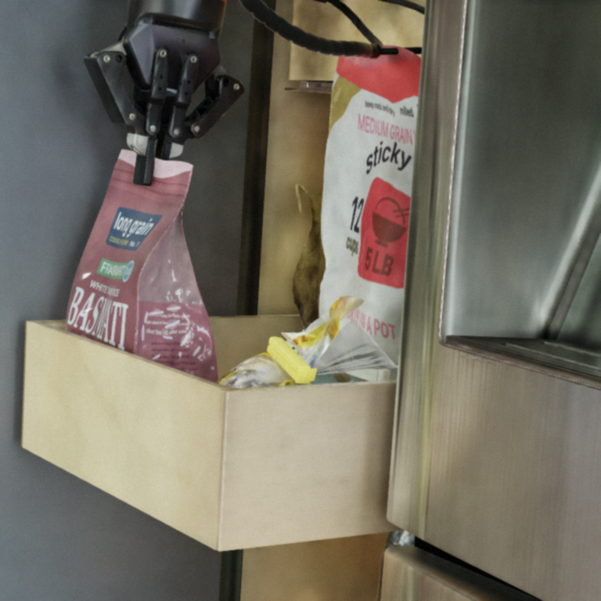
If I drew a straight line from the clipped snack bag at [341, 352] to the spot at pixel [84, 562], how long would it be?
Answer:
around 378 mm
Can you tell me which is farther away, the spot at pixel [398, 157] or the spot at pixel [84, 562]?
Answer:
the spot at pixel [84, 562]
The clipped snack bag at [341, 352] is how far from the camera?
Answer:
around 1081 mm
